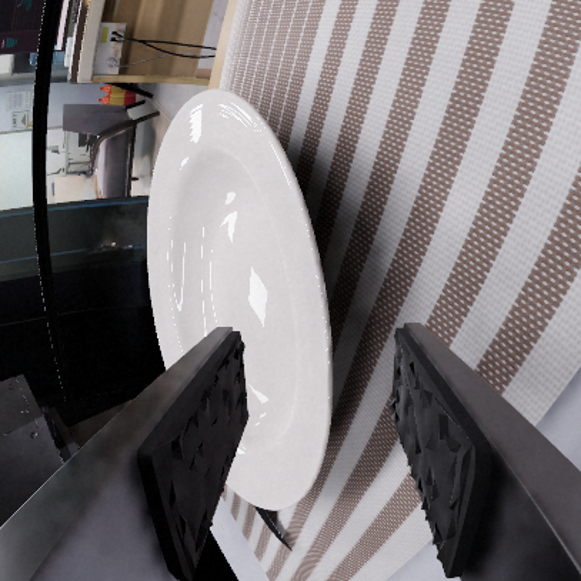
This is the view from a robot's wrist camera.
range to the surface at (339, 337): 162 millimetres
farther-by the surface at (354, 7) vs the surface at (577, 534): 109 millimetres
viewer distance to the surface at (269, 153): 124 millimetres
camera range to the surface at (221, 571): 1059 millimetres
depth to the surface at (418, 484): 57 millimetres
